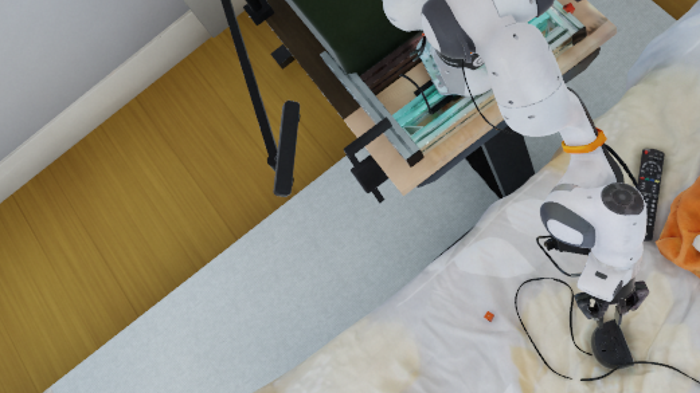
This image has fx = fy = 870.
range to the spot at (474, 209) (cm) ... 266
farther from camera (the spot at (231, 95) vs the spot at (571, 314)) ... spot at (231, 95)
depth at the spot at (644, 28) (cm) ... 274
the spot at (417, 124) depth estimate (cm) ... 202
the spot at (414, 313) depth from viewpoint (cm) ... 189
the spot at (692, 183) depth (cm) ... 180
